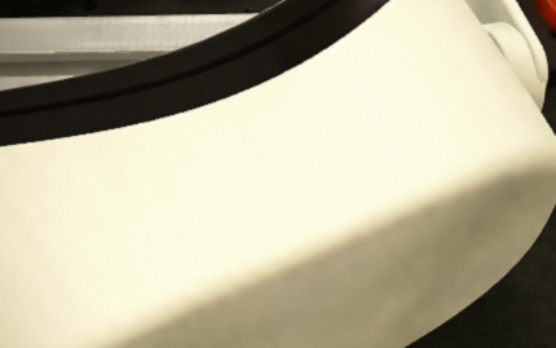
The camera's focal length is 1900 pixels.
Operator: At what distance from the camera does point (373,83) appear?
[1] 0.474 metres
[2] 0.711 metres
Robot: 1
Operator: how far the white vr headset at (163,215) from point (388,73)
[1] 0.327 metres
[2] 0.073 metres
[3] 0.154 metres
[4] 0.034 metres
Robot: 2
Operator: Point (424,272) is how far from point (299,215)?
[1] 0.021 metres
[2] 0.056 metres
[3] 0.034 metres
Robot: 2
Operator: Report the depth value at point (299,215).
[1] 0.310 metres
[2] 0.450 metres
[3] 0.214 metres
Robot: 2
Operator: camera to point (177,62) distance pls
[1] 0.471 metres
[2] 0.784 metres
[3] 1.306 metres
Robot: 1
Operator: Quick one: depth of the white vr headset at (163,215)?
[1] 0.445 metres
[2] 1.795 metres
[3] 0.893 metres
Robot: 1
